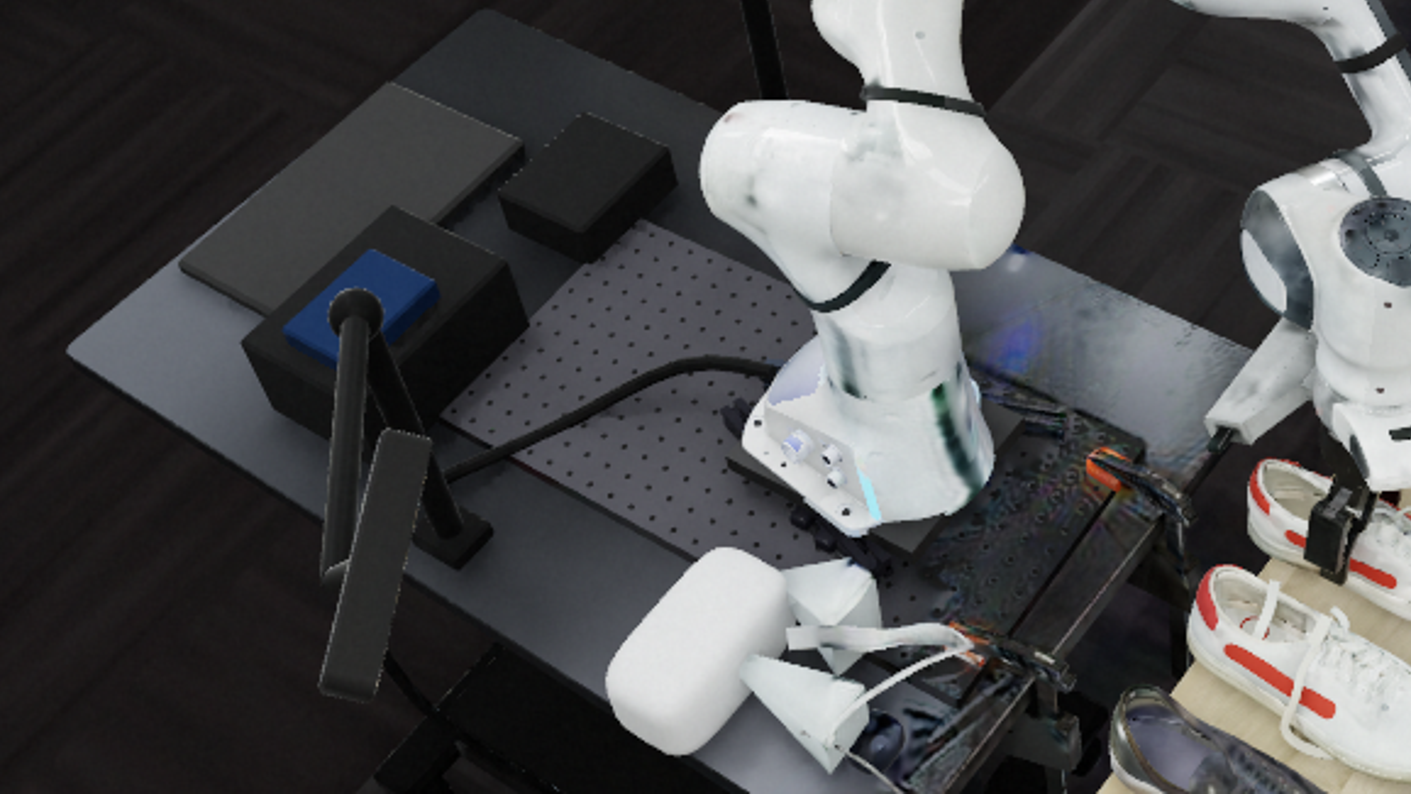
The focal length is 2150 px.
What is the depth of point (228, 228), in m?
2.250
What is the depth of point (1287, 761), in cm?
163.6
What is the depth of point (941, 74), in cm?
157.1
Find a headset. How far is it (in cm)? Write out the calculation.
Position in the image: (721, 597)
Endpoints: (625, 641), (912, 672)
Apparent size = sqrt((912 - 625)^2 + (672 - 641)^2) = 289 px
True size: about 23.4 cm
Distance from the camera = focal length * true size / apparent size = 2150 * 23.4 / 289 = 174.1 cm
